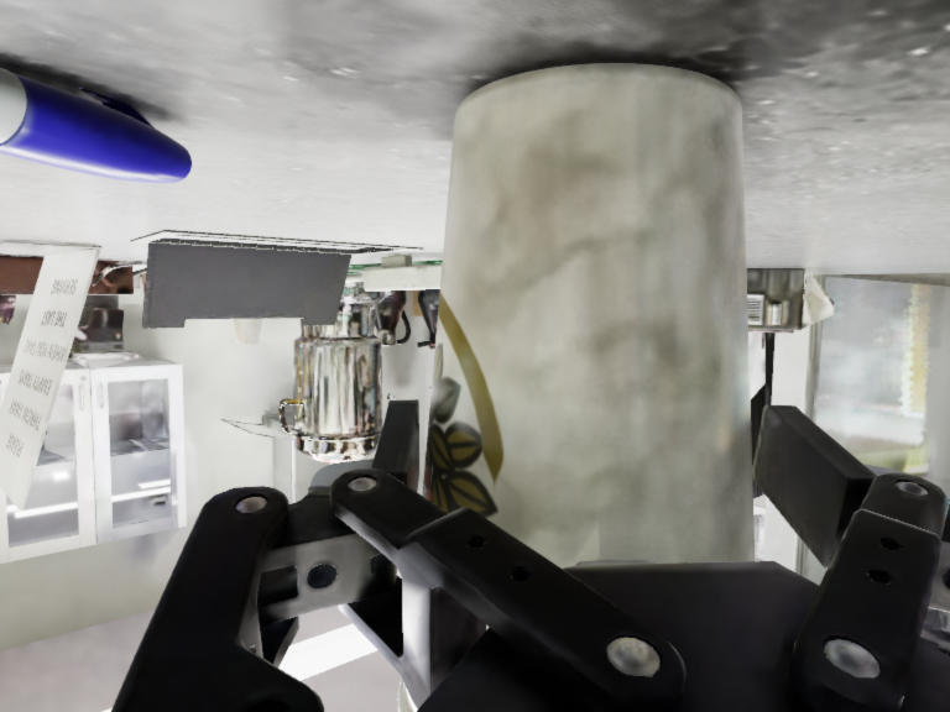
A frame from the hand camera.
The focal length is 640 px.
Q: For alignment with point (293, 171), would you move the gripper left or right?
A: Left.
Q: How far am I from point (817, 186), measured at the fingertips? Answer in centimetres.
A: Approximately 15.7 cm.
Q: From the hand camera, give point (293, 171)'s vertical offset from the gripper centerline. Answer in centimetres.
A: Up 5.7 cm.
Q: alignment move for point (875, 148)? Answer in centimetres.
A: Right 9.1 cm, up 6.7 cm.
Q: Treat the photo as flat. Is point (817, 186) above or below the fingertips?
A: Above.
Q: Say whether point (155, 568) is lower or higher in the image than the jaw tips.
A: Lower.
